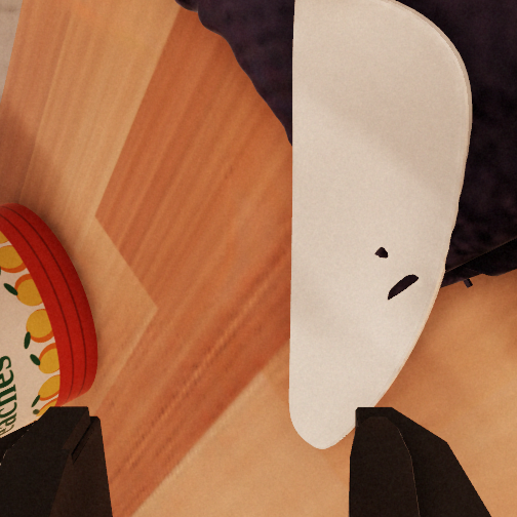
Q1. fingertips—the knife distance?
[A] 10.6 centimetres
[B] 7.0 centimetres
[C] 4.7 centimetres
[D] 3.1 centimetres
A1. [C]

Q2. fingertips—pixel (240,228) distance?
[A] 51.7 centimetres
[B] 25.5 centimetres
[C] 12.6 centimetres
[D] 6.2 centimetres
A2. [D]

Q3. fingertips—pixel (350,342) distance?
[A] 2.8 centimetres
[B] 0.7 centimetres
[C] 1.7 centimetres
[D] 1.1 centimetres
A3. [A]

